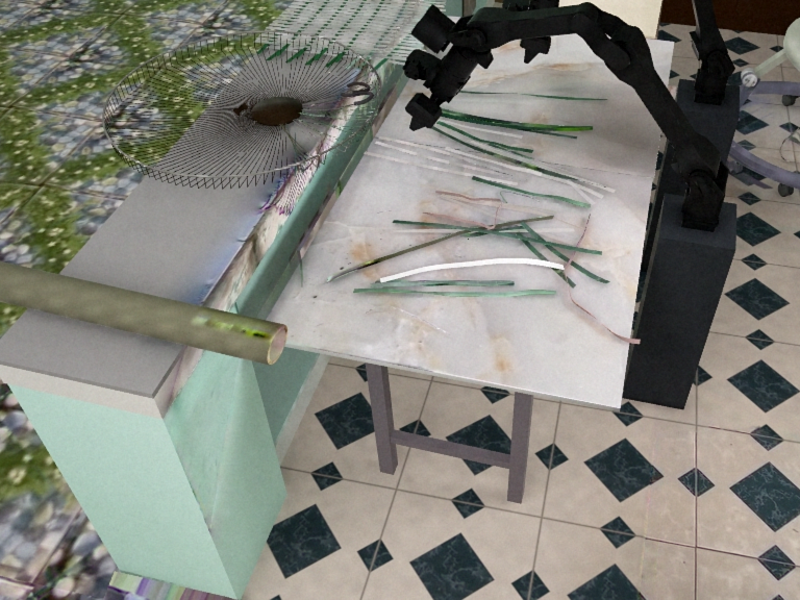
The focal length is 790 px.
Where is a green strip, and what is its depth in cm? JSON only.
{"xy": [383, 290], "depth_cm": 136.5}
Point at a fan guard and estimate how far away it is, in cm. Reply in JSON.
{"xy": [266, 107], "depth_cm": 155.7}
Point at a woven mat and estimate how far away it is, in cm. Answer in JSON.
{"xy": [335, 32], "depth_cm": 181.1}
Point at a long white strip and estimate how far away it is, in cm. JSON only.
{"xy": [465, 265], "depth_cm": 142.1}
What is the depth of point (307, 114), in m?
1.537
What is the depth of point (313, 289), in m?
1.385
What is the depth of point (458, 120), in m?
1.759
